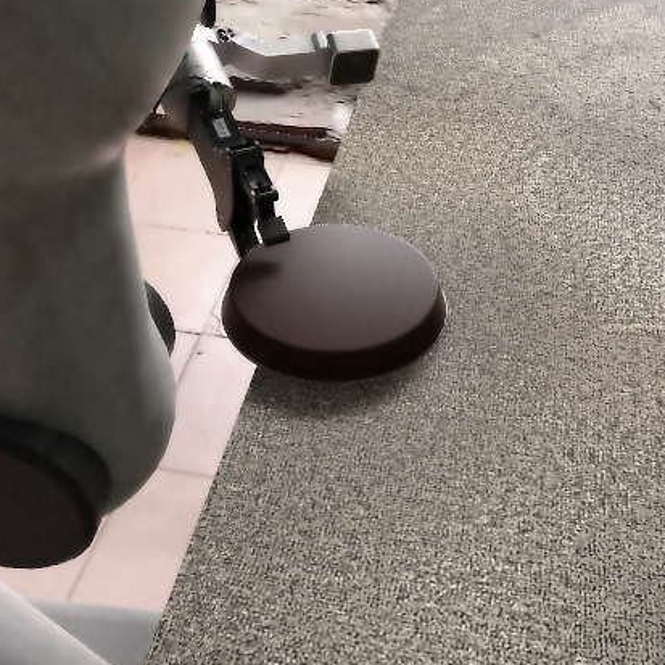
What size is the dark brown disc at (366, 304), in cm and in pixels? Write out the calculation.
Physical size ≈ 15.2 cm
Edge pixels: (222, 304), (447, 304)
Apparent size = 447 − 222 = 225 px
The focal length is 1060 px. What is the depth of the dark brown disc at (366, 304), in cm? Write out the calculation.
Depth = focal length × physical size / apparent size = 1060 × 15.2 / 225 = 71.6 cm
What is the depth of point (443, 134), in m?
0.927
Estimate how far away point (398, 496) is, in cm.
60.8
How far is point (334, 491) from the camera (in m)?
0.610
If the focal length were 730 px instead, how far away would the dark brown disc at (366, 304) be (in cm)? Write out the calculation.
Depth = focal length × physical size / apparent size = 730 × 15.2 / 225 = 49.3 cm
